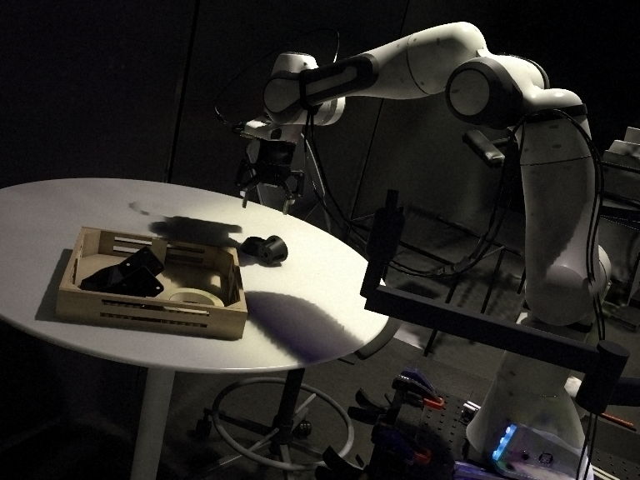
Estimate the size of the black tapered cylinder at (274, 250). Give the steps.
Physical size ~ 6.4 cm
Opposite edges: (263, 262), (284, 241)
Size in the image = sqrt((284 - 263)**2 + (262 - 241)**2) = 30 px
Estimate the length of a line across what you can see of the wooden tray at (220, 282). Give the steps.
Physical size ~ 30.0 cm
Opposite edges: (65, 271), (244, 291)
Size in the image = sqrt((244 - 65)**2 + (291 - 271)**2) = 180 px
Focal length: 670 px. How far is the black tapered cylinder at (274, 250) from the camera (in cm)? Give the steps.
Depth = focal length * physical size / size in the image = 670 * 6.4 / 30 = 142.9 cm
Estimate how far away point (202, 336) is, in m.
1.12
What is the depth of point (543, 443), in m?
1.12
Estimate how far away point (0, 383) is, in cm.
214.2
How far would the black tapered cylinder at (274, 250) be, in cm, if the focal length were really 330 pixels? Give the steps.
Depth = focal length * physical size / size in the image = 330 * 6.4 / 30 = 70.4 cm
